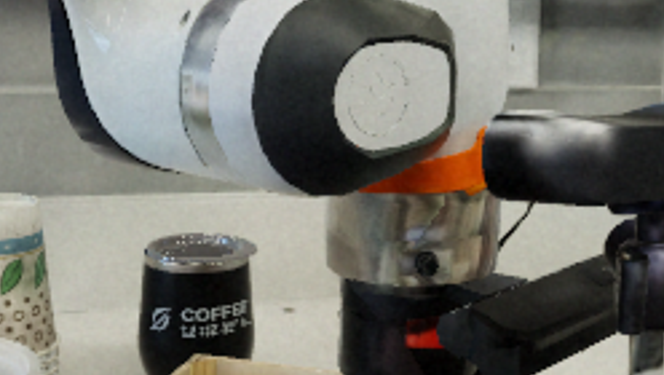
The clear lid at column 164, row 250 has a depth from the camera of 0.925 metres.
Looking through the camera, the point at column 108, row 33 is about 0.534 metres away.
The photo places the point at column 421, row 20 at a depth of 0.505 metres.
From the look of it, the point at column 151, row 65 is 0.512 metres from the camera.
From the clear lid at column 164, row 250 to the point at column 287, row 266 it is 0.253 metres.
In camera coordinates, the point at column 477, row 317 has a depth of 0.513 metres.
